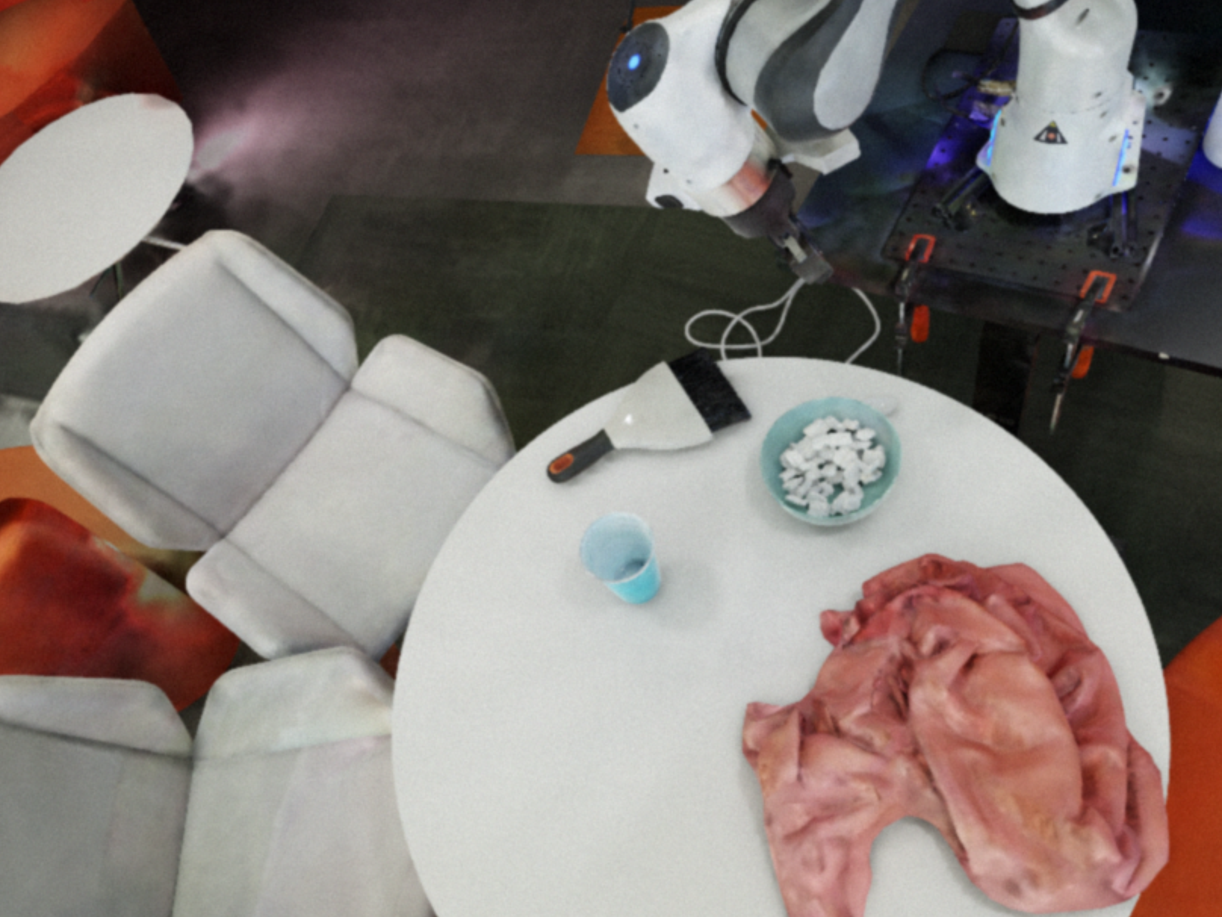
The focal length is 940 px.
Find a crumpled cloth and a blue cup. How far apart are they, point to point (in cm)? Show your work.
Crumpled cloth: pixel (941, 680), depth ≈ 97.1 cm
Blue cup: pixel (623, 557), depth ≈ 122.2 cm
Offset across the image ≈ 33.7 cm
Depth offset = 122.2 − 97.1 = 25.1 cm
Distance = √(offset across the image² + depth offset²) = √(33.7² + 25.1²) = 42.0 cm
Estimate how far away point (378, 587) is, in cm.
166.3
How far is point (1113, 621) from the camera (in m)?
1.04
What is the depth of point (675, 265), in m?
2.42
